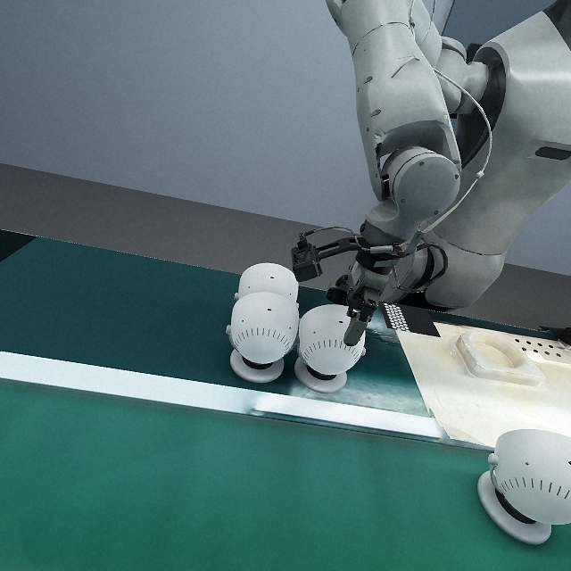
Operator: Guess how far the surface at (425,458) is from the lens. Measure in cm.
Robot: 54.3 centimeters
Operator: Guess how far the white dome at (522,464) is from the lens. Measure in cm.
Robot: 44.4 centimeters
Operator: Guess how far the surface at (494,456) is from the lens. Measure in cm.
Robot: 47.9 centimeters
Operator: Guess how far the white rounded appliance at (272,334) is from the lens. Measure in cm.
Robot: 55.3 centimeters
